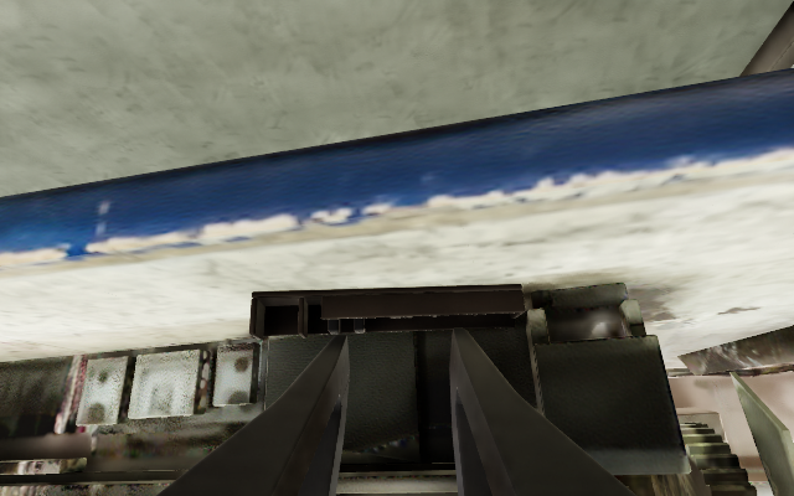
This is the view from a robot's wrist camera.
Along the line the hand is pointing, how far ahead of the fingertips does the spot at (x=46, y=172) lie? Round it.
12 centimetres
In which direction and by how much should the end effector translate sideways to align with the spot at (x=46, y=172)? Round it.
18 centimetres left
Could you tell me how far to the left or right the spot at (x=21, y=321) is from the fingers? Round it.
10 centimetres left
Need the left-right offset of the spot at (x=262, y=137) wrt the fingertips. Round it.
7 centimetres left
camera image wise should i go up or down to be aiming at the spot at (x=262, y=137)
up
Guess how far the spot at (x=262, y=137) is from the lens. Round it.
21 centimetres
